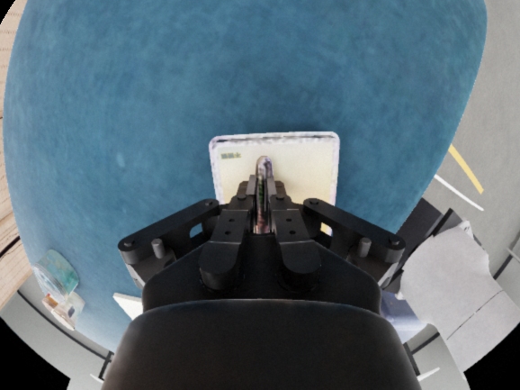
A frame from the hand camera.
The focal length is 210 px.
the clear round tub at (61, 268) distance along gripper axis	0.032 metres
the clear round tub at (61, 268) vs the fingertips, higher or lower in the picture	Lower
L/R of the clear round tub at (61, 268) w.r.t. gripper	Left
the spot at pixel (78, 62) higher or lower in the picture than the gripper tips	Higher
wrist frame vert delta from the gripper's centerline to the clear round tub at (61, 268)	Down by 0.194 metres
